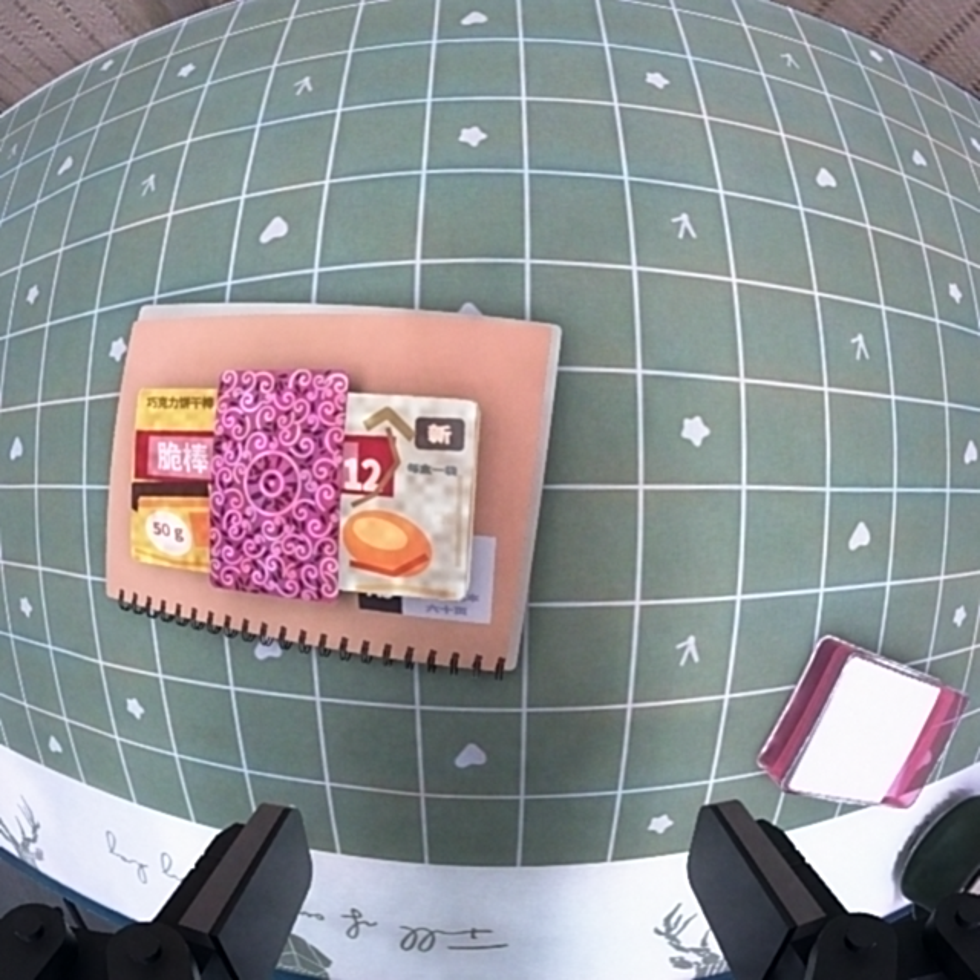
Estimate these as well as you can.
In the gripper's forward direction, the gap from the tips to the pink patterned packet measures 10.2 centimetres.
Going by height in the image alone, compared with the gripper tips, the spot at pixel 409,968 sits lower.
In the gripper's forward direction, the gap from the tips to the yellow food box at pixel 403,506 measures 10.3 centimetres.
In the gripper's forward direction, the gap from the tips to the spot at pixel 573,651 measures 13.1 centimetres.
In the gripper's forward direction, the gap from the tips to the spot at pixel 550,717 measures 13.1 centimetres.
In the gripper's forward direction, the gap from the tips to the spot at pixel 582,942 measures 12.8 centimetres.
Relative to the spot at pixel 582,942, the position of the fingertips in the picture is higher.
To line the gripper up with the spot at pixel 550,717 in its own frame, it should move 2.5 centimetres right and 3.9 centimetres down.
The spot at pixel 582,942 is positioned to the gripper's right.
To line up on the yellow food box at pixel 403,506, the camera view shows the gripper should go up.
